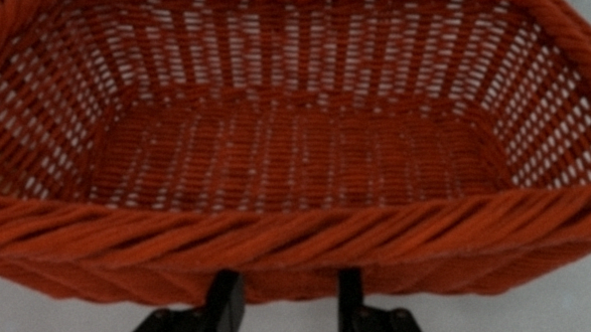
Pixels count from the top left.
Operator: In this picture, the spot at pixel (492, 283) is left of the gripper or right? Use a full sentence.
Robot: In the photo, the spot at pixel (492, 283) is found to the right of the gripper.
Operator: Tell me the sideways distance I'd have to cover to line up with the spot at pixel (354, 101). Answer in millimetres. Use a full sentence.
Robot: The horizontal offset in the image from the tool tip to the spot at pixel (354, 101) is 29 mm to the right.
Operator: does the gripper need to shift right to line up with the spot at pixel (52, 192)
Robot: no
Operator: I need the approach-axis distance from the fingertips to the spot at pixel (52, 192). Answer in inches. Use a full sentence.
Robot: The axial distance from the jaws to the spot at pixel (52, 192) is 2.5 in.
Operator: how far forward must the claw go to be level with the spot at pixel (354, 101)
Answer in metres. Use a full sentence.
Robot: The forward offset of the spot at pixel (354, 101) from the gripper's fingertips along the approach axis is 0.158 m.
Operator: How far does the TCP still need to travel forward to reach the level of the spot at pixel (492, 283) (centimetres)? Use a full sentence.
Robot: Measured along the approach axis, the fingertips are short of the spot at pixel (492, 283) by 2.9 cm.
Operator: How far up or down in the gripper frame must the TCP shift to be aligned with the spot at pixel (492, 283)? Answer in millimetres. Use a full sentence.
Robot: The up/down move of the end effector in its own frame that lines it up with the spot at pixel (492, 283) is 14 mm down.
